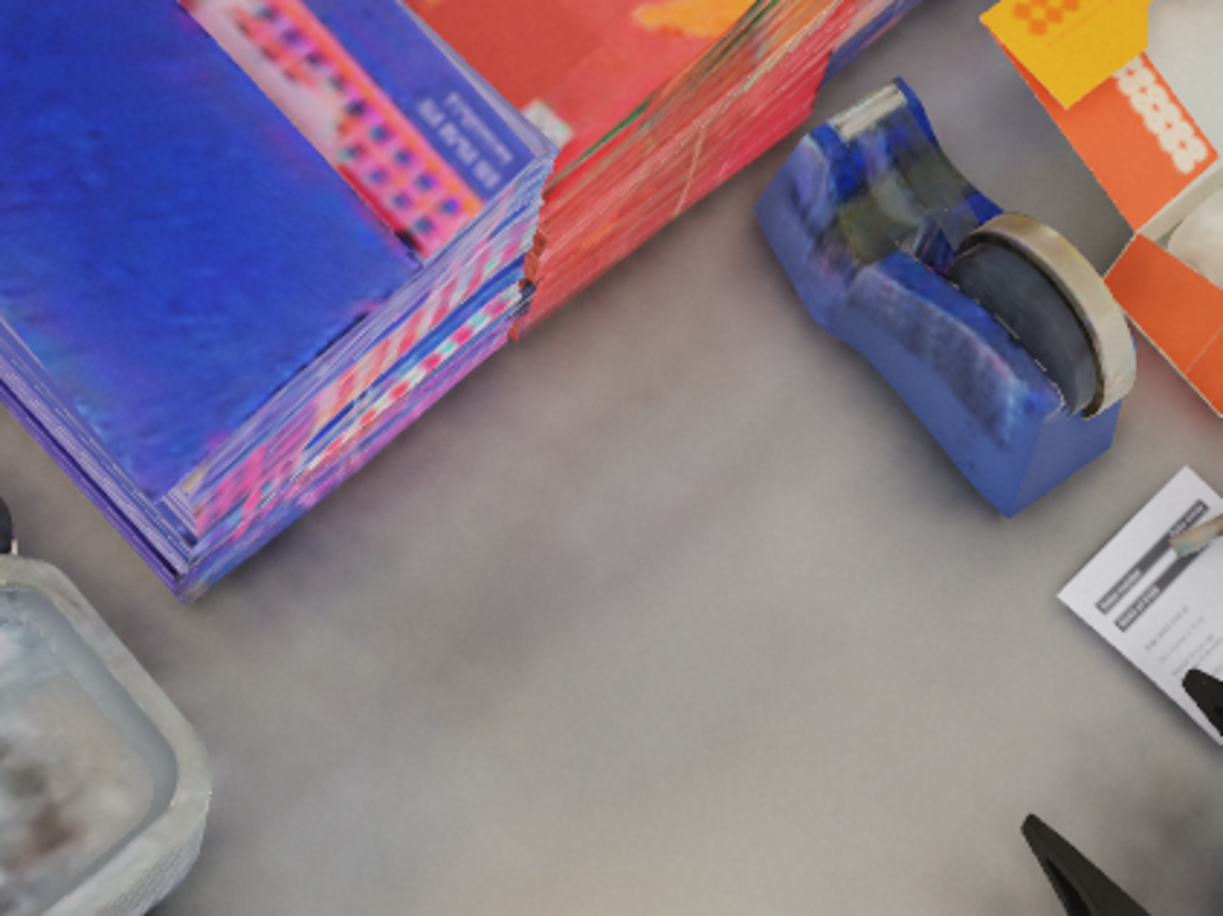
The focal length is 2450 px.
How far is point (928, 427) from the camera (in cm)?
98.7
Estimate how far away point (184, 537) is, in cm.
84.8
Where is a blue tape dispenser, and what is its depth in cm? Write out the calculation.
Location: (870, 178)
Opposite edges: (803, 136), (1106, 451)
Size in pixels = √((1106 − 803)² + (451 − 136)²) = 437 px
True size ≈ 17.6 cm
Depth = focal length × true size ÷ size in pixels = 2450 × 17.6 ÷ 437 = 98.7 cm
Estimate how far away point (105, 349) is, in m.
0.78
